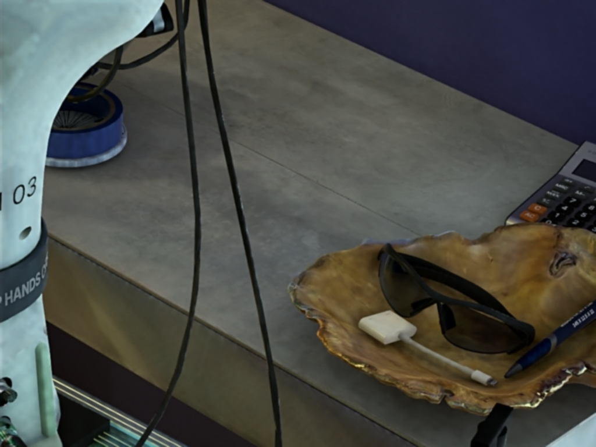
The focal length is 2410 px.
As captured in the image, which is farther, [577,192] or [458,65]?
[458,65]

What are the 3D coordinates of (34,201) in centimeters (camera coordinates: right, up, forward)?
(-16.3, 1.4, 149.0)

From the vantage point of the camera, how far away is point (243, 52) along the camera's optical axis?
221.7cm

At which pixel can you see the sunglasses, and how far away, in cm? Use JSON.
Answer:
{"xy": [398, 291], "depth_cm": 180.2}

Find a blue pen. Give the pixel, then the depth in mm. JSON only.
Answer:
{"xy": [559, 337], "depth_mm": 1790}

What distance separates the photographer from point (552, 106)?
215.1 centimetres

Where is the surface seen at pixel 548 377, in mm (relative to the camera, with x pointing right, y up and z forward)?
(178, -109, 1709)

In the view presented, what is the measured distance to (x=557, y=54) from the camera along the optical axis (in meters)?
2.125

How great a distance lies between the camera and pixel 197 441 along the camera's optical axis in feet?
8.726

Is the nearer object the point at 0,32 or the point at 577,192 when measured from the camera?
the point at 0,32

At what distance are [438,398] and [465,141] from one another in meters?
0.472

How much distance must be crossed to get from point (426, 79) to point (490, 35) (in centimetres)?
7.4

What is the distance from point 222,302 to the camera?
72.93 inches

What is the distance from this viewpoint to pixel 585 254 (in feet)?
6.132

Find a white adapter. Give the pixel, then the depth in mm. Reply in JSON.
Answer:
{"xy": [397, 328], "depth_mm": 1787}

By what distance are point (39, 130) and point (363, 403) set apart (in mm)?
404

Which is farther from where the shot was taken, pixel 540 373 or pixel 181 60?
pixel 540 373

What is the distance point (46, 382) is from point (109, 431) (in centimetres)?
7.8

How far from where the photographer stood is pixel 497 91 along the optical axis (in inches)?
86.07

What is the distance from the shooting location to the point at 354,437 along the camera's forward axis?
175.7cm
